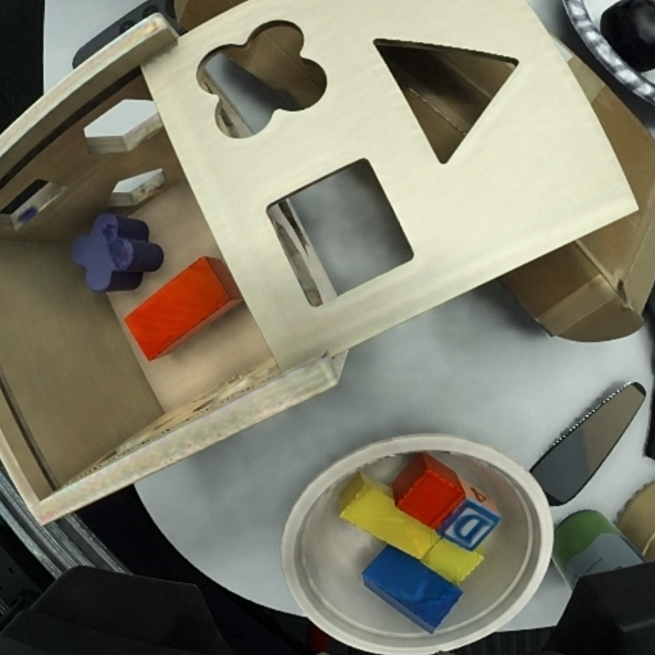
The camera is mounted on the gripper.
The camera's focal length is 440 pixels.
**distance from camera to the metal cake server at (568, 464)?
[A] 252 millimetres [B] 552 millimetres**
A

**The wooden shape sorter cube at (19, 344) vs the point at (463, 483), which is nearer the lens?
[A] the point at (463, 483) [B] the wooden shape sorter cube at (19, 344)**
B

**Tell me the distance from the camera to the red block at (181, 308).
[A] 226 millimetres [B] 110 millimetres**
A

